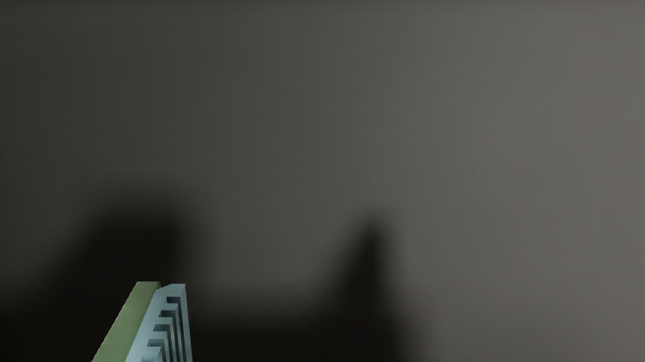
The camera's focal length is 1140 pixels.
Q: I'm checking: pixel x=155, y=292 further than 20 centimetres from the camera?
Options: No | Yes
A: No
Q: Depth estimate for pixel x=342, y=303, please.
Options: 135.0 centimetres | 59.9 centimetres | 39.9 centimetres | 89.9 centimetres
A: 39.9 centimetres
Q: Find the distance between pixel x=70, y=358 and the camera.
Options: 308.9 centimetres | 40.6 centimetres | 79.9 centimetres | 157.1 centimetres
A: 40.6 centimetres
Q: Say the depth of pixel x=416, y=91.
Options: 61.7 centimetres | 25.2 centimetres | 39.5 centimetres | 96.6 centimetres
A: 39.5 centimetres
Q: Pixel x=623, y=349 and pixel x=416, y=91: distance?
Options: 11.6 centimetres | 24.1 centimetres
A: 11.6 centimetres
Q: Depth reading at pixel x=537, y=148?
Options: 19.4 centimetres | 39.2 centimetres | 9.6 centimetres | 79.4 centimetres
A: 39.2 centimetres
